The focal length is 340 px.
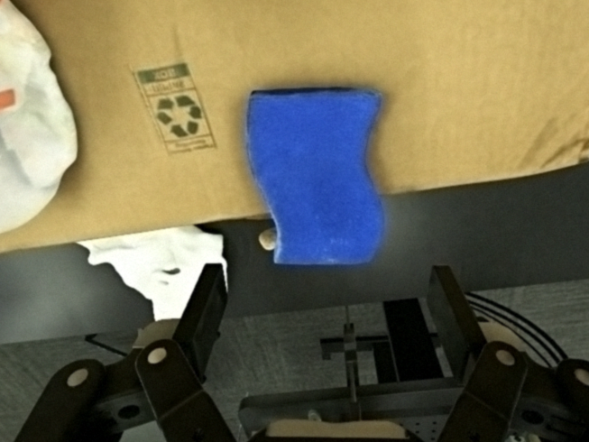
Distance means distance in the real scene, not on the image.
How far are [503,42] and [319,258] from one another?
0.520 ft

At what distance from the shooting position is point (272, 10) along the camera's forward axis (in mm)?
153

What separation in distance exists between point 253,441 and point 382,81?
0.526 feet

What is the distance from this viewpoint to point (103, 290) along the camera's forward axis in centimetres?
64.6

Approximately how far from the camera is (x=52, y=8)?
0.523 feet

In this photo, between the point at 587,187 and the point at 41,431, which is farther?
the point at 587,187

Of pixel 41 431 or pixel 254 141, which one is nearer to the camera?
pixel 41 431

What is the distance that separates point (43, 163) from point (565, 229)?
662 millimetres

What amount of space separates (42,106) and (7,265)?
584 mm

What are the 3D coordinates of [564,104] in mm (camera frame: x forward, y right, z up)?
(169, 147, 64)

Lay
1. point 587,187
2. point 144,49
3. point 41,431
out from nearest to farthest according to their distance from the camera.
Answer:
point 41,431, point 144,49, point 587,187

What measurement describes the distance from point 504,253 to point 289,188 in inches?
20.10

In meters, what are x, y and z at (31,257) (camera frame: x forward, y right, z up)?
(0.611, -0.439, -0.054)

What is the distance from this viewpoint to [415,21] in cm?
15.2

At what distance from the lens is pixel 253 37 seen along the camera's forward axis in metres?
0.162

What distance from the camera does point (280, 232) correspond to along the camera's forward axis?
0.207 m

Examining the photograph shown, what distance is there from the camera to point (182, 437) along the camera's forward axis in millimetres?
82

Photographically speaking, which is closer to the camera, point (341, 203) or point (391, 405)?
point (341, 203)

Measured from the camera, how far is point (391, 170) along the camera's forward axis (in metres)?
0.200

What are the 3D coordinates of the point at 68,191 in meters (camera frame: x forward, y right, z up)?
(0.220, -0.139, 0.021)

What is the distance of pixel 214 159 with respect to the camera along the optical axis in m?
0.202

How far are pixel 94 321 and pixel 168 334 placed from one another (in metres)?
0.683

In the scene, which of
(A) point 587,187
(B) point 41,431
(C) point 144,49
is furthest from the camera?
(A) point 587,187
